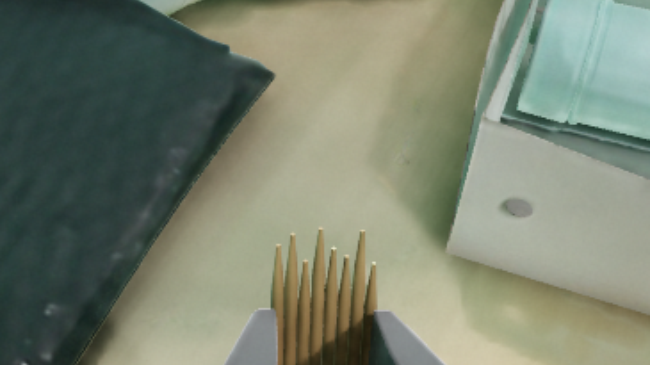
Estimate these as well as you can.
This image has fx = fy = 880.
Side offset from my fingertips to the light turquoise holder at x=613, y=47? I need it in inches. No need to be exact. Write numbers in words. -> four inches right
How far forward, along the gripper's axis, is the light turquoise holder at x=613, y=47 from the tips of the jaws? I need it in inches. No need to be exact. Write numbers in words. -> seven inches
